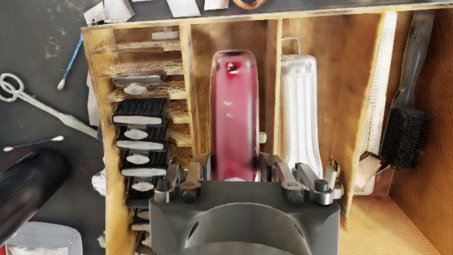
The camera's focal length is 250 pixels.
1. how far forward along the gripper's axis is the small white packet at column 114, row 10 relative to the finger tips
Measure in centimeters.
1.6 centimeters
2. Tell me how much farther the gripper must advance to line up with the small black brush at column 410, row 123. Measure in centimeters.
2.0 centimeters
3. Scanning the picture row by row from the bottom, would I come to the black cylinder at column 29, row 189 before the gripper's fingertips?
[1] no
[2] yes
2
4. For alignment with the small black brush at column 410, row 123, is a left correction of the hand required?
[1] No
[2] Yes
1
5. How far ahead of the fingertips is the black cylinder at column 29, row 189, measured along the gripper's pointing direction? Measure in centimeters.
0.8 centimeters
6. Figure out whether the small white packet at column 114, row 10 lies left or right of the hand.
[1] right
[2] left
2
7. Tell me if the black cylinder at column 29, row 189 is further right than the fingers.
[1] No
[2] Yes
1
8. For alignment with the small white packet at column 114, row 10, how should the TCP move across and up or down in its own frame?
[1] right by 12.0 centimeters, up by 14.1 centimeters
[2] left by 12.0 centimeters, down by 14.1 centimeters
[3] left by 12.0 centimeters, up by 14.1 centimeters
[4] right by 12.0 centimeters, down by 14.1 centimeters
3
